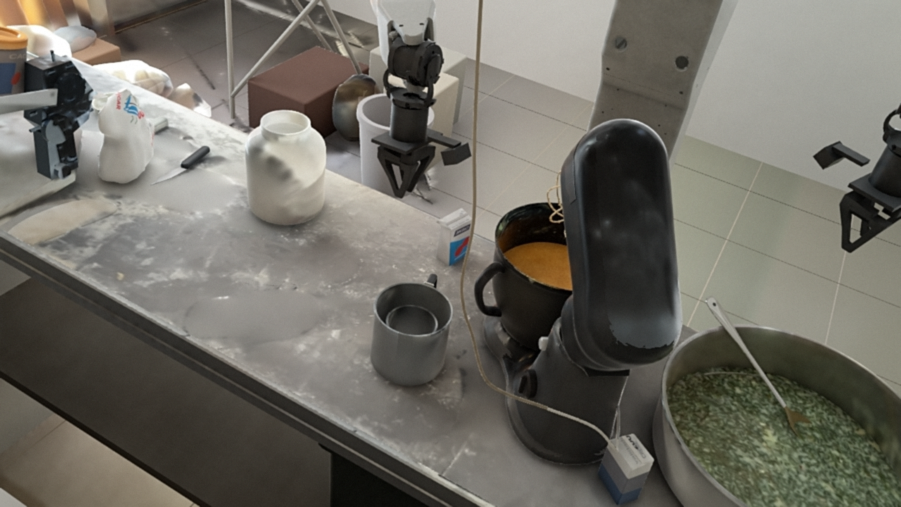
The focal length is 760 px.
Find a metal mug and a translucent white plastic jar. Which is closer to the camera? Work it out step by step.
Metal mug: pixel (407, 355), depth ≈ 117.1 cm
Translucent white plastic jar: pixel (282, 141), depth ≈ 140.1 cm
Comparison: 117.1 < 140.1
Answer: metal mug
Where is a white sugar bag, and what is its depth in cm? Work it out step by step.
Position in the image: (129, 134)
Opposite edges: (125, 88), (125, 182)
Apparent size = 182 - 88 = 94 px
Actual size ≈ 18.6 cm
Depth = focal length * actual size / apparent size = 760 * 18.6 / 94 = 150.4 cm
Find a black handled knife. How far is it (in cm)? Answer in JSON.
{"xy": [203, 152], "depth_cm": 164.0}
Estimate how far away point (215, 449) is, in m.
1.58
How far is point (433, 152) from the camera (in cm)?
120.4
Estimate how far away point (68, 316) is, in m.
1.81
